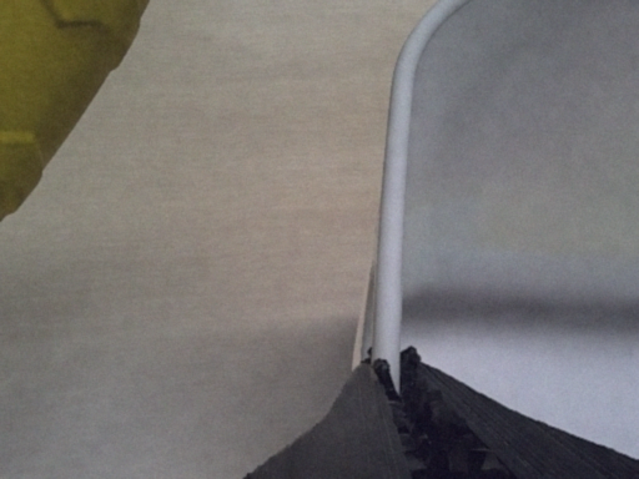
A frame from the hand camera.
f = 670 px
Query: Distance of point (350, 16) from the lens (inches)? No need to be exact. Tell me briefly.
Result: I'd say 12 inches.
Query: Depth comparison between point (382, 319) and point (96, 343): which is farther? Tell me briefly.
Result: point (96, 343)
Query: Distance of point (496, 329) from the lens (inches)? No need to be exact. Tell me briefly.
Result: Point (496, 329) sits about 10 inches away.
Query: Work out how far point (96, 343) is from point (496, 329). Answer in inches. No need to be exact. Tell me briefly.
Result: I get 6 inches.
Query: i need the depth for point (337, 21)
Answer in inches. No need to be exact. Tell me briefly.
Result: Roughly 12 inches.
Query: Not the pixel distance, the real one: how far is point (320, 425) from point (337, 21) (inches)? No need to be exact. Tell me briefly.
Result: Around 11 inches, point to point.
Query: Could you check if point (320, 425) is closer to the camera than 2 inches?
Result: no
